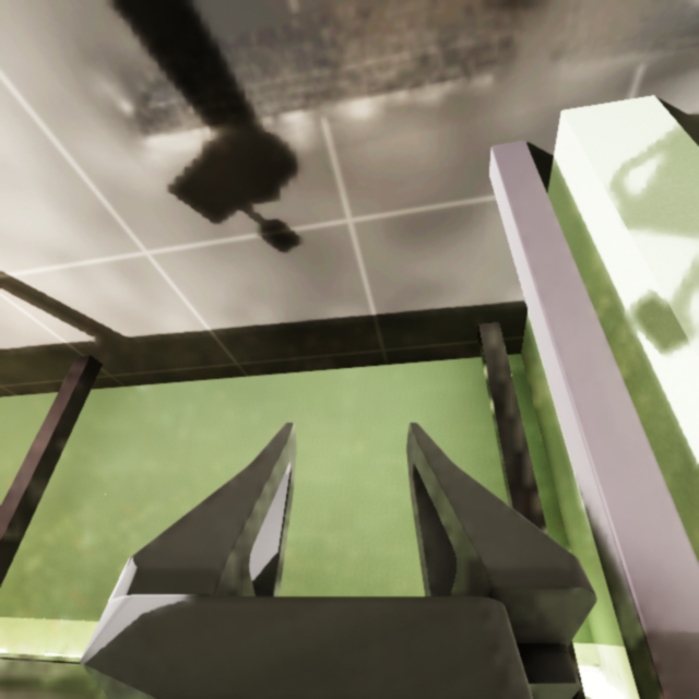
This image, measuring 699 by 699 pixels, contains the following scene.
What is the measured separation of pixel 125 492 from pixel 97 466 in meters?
0.14

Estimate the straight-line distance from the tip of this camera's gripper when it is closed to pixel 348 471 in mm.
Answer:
885

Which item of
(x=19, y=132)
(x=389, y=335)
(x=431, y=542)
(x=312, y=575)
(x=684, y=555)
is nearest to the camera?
(x=431, y=542)

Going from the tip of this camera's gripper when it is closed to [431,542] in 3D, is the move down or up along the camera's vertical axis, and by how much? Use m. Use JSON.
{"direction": "down", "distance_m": 0.028}

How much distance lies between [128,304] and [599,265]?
0.96m

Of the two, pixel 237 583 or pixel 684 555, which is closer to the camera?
pixel 237 583

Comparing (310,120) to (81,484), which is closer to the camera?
(310,120)

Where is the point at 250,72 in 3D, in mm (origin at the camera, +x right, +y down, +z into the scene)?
(-136, -380, 550)

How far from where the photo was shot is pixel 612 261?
471 millimetres

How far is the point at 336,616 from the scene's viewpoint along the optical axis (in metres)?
0.07

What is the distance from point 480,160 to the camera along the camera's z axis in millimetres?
640

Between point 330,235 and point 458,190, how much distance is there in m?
0.24

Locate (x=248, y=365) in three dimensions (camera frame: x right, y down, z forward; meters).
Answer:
(-0.296, 0.046, 1.175)

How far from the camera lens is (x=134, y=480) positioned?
1.10 m

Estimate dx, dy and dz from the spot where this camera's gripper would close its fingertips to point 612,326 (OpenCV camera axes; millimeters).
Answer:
(321, -61, 341)

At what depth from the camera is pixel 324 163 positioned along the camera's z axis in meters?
0.65

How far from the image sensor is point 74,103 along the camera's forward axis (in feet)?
1.94

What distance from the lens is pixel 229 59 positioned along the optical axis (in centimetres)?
53.8

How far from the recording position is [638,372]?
43.9 centimetres

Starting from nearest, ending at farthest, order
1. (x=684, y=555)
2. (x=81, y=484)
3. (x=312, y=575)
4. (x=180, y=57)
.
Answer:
(x=684, y=555) → (x=180, y=57) → (x=312, y=575) → (x=81, y=484)

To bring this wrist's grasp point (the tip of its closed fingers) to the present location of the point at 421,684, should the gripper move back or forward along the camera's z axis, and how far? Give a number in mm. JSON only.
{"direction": "back", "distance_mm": 90}

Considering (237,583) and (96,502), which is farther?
(96,502)

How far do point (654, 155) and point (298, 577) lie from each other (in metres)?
0.96

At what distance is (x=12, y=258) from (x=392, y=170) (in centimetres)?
81.8

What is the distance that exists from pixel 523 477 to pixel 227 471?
0.72m

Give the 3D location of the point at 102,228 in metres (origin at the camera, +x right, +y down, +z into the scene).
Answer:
(-0.482, -0.235, 0.780)

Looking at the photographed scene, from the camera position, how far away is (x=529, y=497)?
739 millimetres
